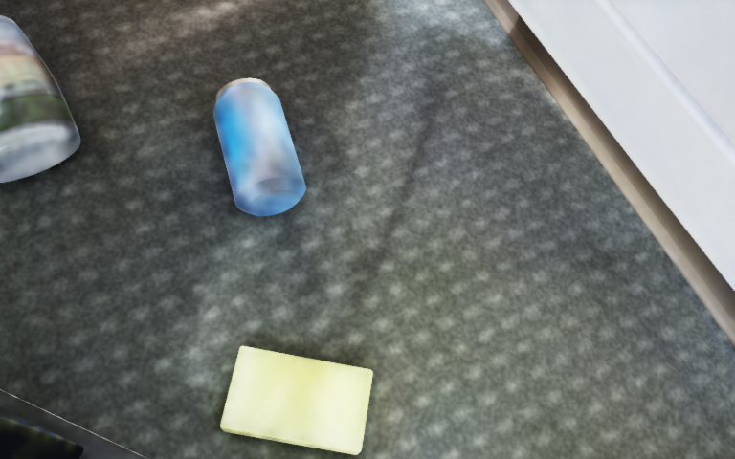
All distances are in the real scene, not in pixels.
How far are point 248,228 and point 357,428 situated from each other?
0.212 meters

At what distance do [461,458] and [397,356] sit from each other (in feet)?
0.330

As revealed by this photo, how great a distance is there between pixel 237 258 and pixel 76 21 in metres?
0.329

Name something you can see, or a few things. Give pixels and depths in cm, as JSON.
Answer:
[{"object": "yellow sponge", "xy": [293, 390], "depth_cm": 50.0}]

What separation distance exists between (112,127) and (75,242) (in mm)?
126

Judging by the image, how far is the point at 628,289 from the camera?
1.979 feet

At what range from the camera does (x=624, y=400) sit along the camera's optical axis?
0.555 m

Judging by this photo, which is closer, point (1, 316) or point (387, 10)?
point (1, 316)

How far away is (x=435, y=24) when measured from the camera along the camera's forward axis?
72.0cm

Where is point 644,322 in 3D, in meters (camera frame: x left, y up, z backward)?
(-0.267, -0.090, -0.590)

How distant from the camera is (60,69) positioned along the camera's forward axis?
2.063 feet

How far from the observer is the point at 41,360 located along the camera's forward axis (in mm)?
507

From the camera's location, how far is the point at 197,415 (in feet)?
1.653

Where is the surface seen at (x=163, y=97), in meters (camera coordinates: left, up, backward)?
(0.211, 0.137, -0.630)

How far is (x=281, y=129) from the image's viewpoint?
565 millimetres

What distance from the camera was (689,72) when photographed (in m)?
0.385

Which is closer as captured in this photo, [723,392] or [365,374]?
[365,374]

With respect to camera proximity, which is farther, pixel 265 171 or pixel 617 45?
pixel 265 171
